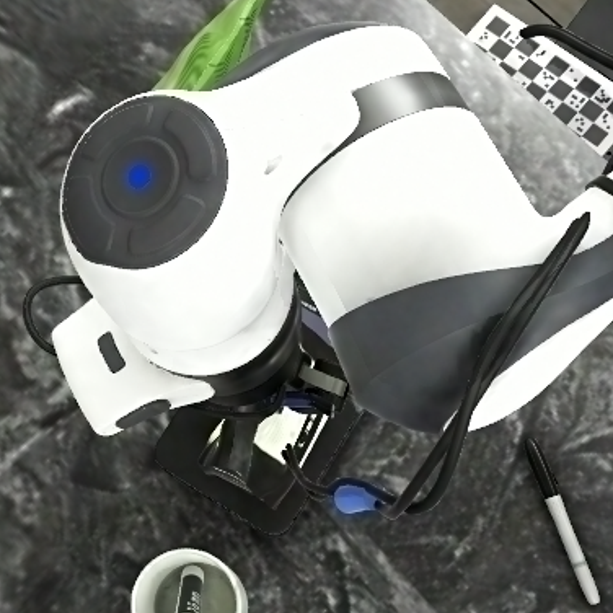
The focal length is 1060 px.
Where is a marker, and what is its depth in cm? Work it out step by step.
Pixel: (579, 560)
Opposite edges: (552, 497), (596, 604)
Size in pixels = sqrt((596 - 552)^2 + (604 - 497)^2) = 116 px
True size ≈ 8.6 cm
Depth = focal length * true size / size in pixels = 1060 * 8.6 / 116 = 78.6 cm
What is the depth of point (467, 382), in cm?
39.4
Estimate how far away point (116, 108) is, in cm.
41.1
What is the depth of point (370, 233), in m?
0.407
